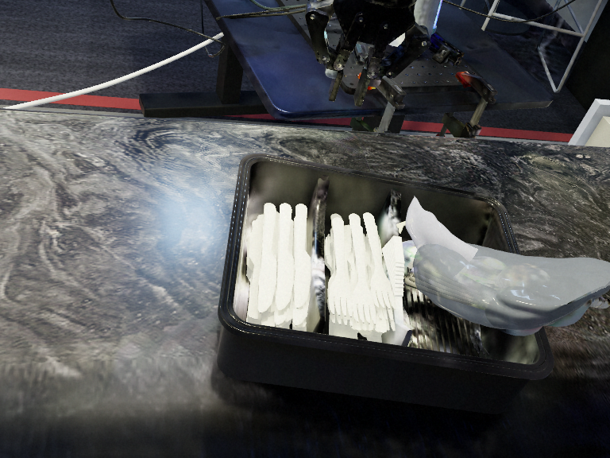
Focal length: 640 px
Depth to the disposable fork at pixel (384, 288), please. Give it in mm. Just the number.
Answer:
631
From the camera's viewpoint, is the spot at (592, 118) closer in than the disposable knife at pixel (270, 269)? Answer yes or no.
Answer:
no
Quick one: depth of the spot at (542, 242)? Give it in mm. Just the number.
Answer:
813
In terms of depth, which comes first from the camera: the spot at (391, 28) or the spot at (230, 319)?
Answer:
spot at (230, 319)
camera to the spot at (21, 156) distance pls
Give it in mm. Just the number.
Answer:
719
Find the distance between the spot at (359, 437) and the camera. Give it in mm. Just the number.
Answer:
559
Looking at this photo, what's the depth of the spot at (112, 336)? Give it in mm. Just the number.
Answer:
578
